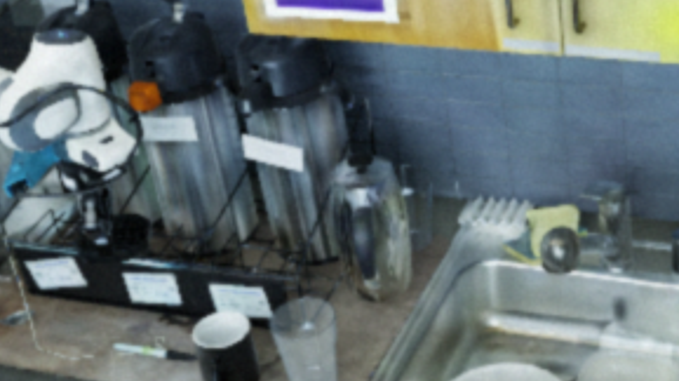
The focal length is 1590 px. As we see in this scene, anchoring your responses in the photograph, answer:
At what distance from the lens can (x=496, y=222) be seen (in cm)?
256.7

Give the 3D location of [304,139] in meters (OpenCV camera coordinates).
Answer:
(-0.052, -0.076, 2.408)

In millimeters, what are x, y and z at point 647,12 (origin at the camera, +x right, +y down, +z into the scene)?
(387, -224, 1976)

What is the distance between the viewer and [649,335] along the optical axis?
2.45 metres

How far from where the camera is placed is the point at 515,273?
8.175ft

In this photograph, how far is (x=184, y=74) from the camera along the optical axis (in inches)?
95.34

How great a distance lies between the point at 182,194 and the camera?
2.53 m

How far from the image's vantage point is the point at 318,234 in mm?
2496

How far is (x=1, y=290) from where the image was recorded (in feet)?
8.63

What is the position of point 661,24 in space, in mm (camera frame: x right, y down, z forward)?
(406, -209, 1977)

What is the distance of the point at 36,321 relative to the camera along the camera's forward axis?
8.349 ft

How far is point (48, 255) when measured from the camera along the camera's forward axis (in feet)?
8.31
